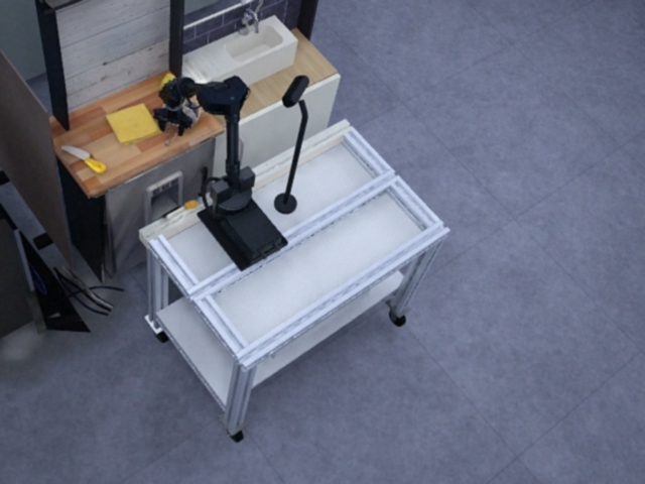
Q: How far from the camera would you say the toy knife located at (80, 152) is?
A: 2.07 m
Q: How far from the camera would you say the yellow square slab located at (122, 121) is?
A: 2.14 m
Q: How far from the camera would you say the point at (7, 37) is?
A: 2.58 m
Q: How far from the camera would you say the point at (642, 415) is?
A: 2.56 m
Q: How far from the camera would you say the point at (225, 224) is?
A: 1.99 m
